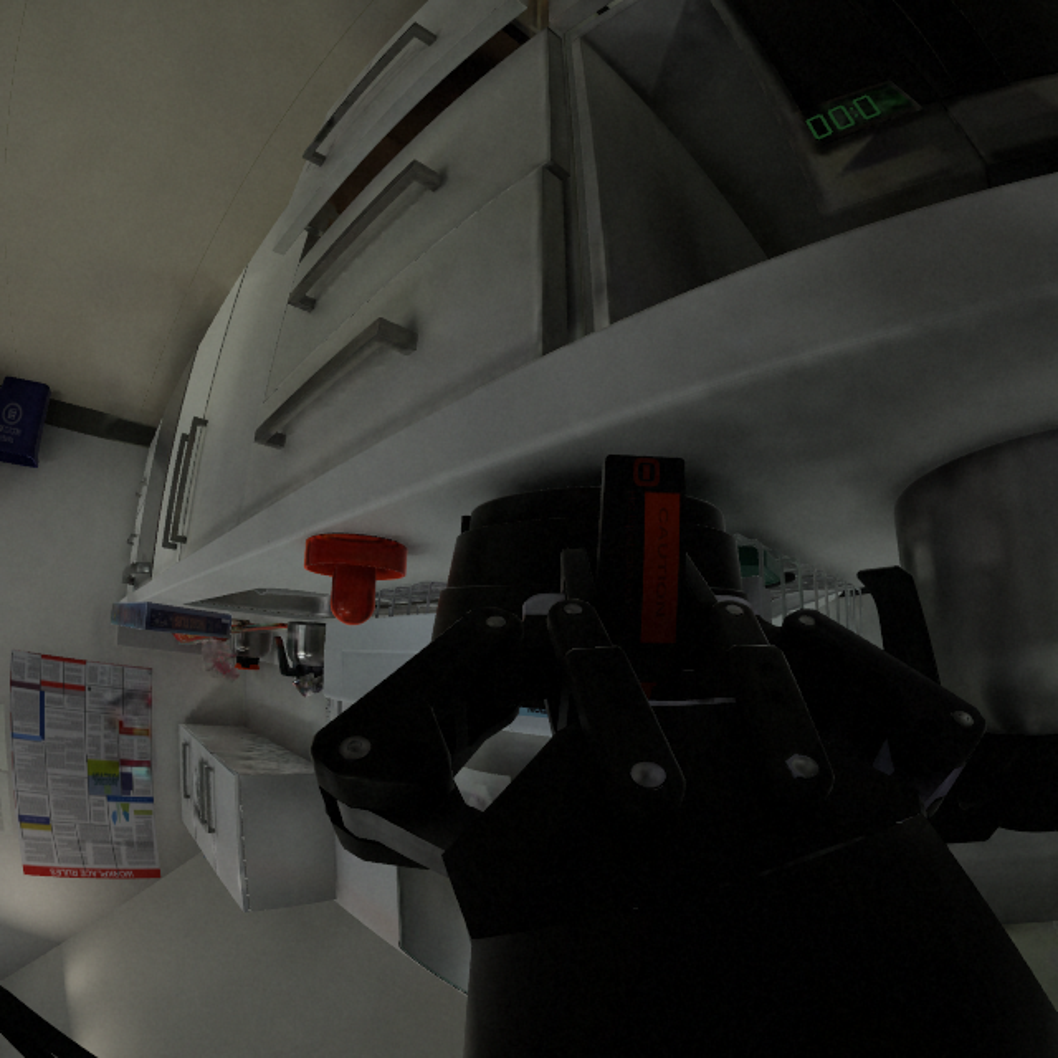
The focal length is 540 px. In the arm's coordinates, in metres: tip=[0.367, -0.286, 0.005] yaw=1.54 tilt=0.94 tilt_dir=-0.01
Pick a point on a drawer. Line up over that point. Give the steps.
Drawer: at (480, 133)
Spot straight below the gripper: (618, 431)
Error right in the picture ≈ -0.072 m
Error up in the picture ≈ -0.093 m, ignoring height (the point only appears above the landing spot because of the viewpoint)
Picture right, in the arm's axes = (cos(yaw), sin(yaw)) = (cos(1.54), sin(1.54)) = (0.031, 1.000)
Picture up, in the arm's axes = (-sin(yaw), cos(yaw)) = (-1.000, 0.031)
Move = error right · picture right + error up · picture up = -0.072 · (0.031, 1.000) + (-0.093) · (-1.000, 0.031) = (0.091, -0.075) m
Target = tip + move = (0.367, -0.286) + (0.091, -0.075) = (0.458, -0.361) m
Length of the move = √(0.091² + (-0.075)²) = 0.118 m
Lined up to begin with (within 0.02 m)? 0.118 ≥ 0.02, so no
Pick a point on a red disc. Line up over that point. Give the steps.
Red disc: at (334, 549)
Spot straight below the gripper: (618, 431)
Error right in the picture ≈ -0.156 m
Error up in the picture ≈ -0.163 m
Picture right, in the arm's axes = (cos(yaw), sin(yaw)) = (cos(1.54), sin(1.54)) = (0.031, 1.000)
Picture up, in the arm's axes = (-sin(yaw), cos(yaw)) = (-1.000, 0.031)
Move = error right · picture right + error up · picture up = -0.156 · (0.031, 1.000) + (-0.163) · (-1.000, 0.031) = (0.158, -0.161) m
Target = tip + move = (0.367, -0.286) + (0.158, -0.161) = (0.525, -0.447) m
Length of the move = √(0.158² + (-0.161)²) = 0.226 m
Lined up to begin with (within 0.02 m)? 0.226 ≥ 0.02, so no
